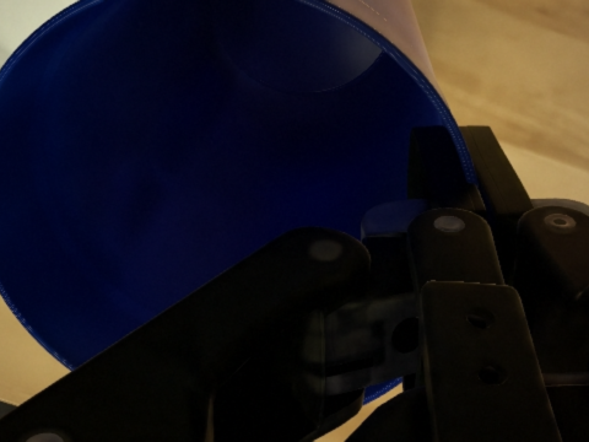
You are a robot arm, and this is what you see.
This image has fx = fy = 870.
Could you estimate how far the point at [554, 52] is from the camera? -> 34.7 cm.
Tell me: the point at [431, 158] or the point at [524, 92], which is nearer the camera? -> The point at [431, 158].
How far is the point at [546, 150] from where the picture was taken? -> 36.7 cm.
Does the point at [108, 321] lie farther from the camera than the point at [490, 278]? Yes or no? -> Yes.
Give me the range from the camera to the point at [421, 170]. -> 15.1 cm.
